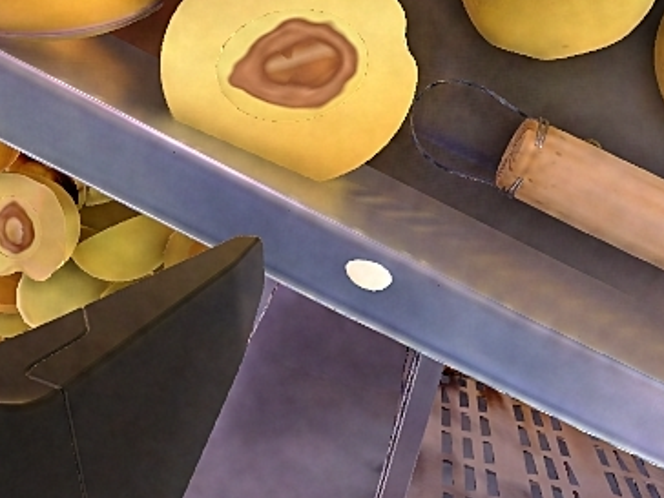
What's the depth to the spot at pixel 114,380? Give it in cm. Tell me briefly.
Estimated at 7.1 centimeters.
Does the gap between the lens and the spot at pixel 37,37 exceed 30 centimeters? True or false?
False.
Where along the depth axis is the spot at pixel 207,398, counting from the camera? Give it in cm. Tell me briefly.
I'd say 9.4 centimeters.
